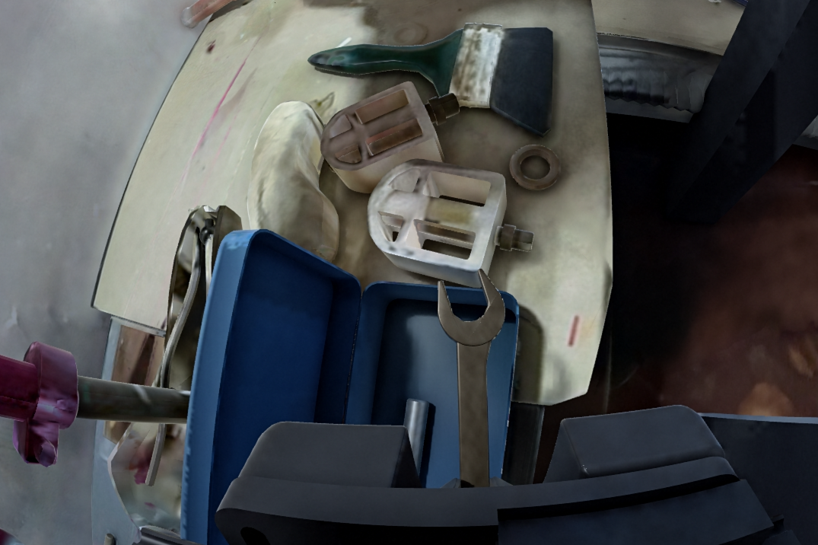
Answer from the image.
The brown ring at [556, 163]: lateral and vertical shift needed to align the TCP? Answer: 0.061 metres right and 0.100 metres up.
how do i move the hand so it points straight at the white pedal at [410, 216], left/right and up/down Answer: 0.036 metres left and 0.071 metres up.
By how much should the gripper move forward to bring its tips level with the green paint brush at [495, 52]? Answer: 0.238 metres.
Determine the lateral and vertical displacement of the end effector required to align it with the green paint brush at [495, 52] in the tool frame. Answer: 0.023 metres right and 0.185 metres up.
Tell me the distance from the viewpoint to the brown ring at [556, 163]. Answer: 0.277 metres.
Robot, how far forward along the gripper's pointing direction is the white pedal at [410, 216] from your fingertips? Answer: 0.138 metres.
